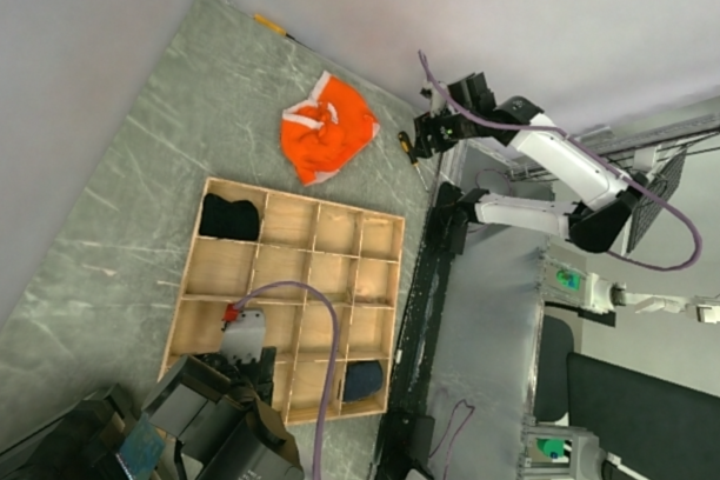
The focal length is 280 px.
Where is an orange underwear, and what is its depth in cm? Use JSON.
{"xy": [335, 117], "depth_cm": 69.8}
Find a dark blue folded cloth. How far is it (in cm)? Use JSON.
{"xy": [357, 381], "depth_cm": 62.0}
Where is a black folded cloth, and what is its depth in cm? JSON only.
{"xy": [231, 222], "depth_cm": 54.2}
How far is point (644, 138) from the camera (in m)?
0.666
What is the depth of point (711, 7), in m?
0.444
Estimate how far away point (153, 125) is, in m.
0.544
